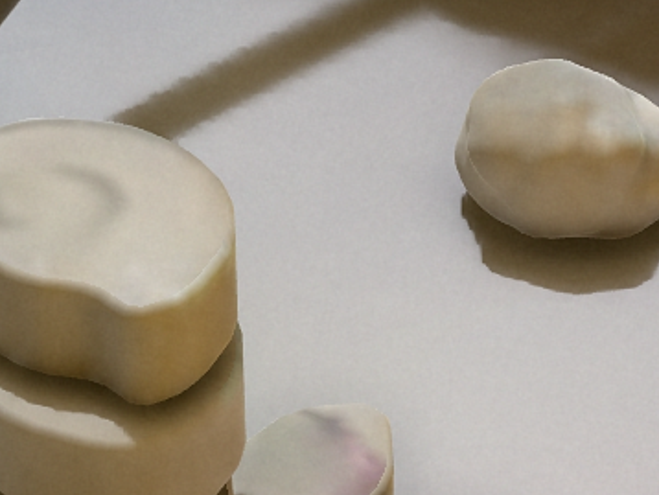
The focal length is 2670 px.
**How far does the spot at (x=466, y=183) lie from the point of view of this shot? Reply in plain English.**
It's about 57.5 centimetres away.

**Which one is closer to the lens, the spot at (x=284, y=225) or the spot at (x=57, y=306), in this image? Reply in plain English.**
I'd say the spot at (x=57, y=306).

**What's the distance from my viewpoint to the spot at (x=271, y=269)? Reply in plain English.**
Depth: 56.6 centimetres.

**Estimate the camera's range to the spot at (x=407, y=63). Reply in plain English.**
64.1 centimetres or so.

**dist the spot at (x=267, y=444) to the spot at (x=407, y=63)? Reply in plain English.**
Around 18.0 centimetres, point to point.

**Depth to the spot at (x=613, y=15), please. Reply in plain English.**
Roughly 66.1 centimetres from the viewpoint.

